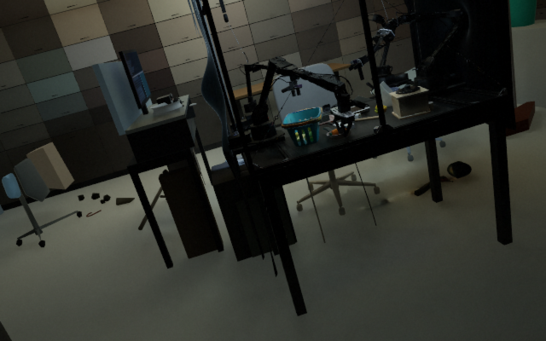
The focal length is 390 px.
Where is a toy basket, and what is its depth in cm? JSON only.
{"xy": [299, 125], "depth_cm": 178.9}
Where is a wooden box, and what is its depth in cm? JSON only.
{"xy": [417, 98], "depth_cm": 184.8}
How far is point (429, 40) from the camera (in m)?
2.27
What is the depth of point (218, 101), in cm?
208.5
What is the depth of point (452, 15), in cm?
202.1
